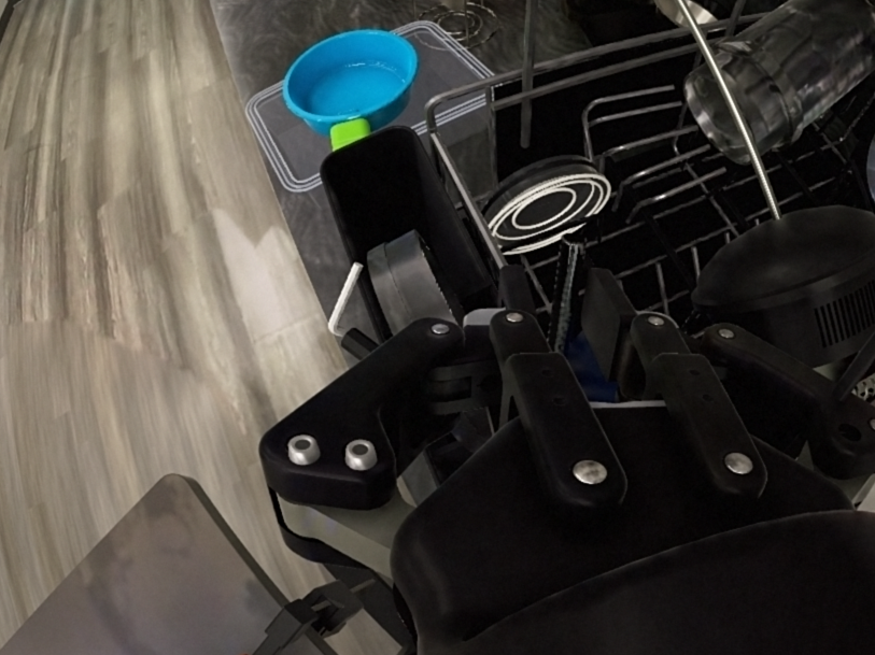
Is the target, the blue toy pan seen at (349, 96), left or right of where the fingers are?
Left.
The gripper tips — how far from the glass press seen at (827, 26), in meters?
Roughly 0.25 meters.
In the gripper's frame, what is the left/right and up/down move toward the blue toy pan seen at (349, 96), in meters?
Left 0.13 meters; up 0.05 meters.
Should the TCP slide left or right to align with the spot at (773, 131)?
Right.
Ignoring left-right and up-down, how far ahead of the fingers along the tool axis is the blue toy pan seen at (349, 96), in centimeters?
Roughly 31 centimeters.
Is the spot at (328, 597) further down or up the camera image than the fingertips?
Down.
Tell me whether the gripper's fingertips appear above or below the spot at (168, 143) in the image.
Below.
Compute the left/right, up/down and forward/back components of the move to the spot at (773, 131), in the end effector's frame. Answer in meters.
Right 0.15 meters; up 0.05 meters; forward 0.11 meters.
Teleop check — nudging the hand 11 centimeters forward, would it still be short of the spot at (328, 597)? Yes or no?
No.
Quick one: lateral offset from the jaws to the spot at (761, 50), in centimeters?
Right 14 centimeters.
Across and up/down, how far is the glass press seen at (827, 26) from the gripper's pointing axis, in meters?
Right 0.19 meters; up 0.12 meters.
